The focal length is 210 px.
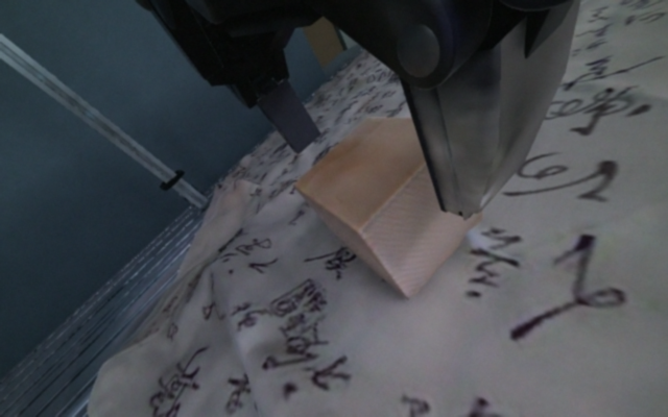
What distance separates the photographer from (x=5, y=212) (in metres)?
0.320

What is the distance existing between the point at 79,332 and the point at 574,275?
0.508 metres

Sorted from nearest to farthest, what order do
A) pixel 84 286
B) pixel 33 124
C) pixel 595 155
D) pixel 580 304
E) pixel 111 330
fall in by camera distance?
pixel 580 304 → pixel 595 155 → pixel 111 330 → pixel 33 124 → pixel 84 286

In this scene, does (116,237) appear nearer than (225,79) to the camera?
No

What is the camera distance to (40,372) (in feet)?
0.895

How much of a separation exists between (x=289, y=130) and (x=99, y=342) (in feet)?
1.098

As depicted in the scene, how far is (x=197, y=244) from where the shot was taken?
0.827 ft

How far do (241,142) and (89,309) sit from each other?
39.6 cm

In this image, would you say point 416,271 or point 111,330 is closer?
point 416,271

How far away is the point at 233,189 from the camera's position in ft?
0.988

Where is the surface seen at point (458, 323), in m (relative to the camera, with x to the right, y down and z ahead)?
(0.051, 0.047, 0.088)

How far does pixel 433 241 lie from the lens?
94 millimetres

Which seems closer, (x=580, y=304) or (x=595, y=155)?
(x=580, y=304)

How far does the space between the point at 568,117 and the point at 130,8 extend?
1.959 ft

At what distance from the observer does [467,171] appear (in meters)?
0.038

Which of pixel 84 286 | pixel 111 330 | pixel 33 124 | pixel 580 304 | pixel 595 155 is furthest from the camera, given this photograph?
pixel 84 286

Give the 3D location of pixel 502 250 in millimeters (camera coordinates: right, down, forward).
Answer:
(77, 19, 98)

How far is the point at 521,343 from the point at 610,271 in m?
0.040

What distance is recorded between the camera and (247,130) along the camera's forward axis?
1.672 feet

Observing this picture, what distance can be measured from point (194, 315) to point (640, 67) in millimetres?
326

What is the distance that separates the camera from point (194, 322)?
0.525 feet

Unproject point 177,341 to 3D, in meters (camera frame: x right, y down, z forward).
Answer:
(-0.118, 0.100, 0.162)

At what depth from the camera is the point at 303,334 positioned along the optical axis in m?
0.107
